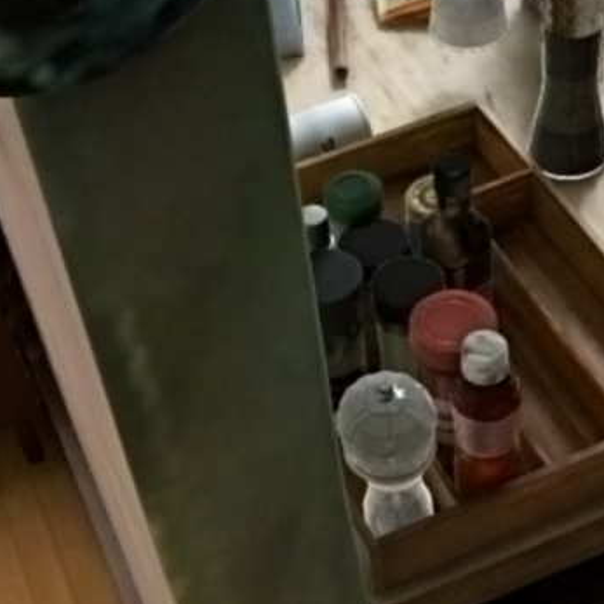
The salt grinder at 484,20 sits deeper in the scene than the clear container at 382,429, by 0.361 m.
The spot at pixel 194,380 appears at a camera distance of 0.657 m.
Looking through the camera, the spot at pixel 401,54 is about 1.280 m away.
Relative to the camera, the spot at pixel 382,120 sits at a depth of 1.217 m.
Along the camera's viewing axis, the spot at pixel 458,73 is 1.251 m out.
